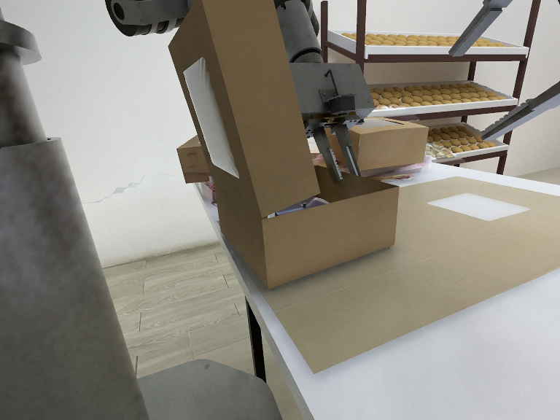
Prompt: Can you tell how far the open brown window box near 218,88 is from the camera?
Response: Maybe 21 centimetres.

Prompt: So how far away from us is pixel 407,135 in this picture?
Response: Maybe 56 centimetres.

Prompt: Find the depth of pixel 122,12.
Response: I'd estimate 48 centimetres.

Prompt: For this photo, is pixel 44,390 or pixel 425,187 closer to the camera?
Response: Pixel 44,390 is nearer.

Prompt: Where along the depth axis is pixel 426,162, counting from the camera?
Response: Maybe 66 centimetres.

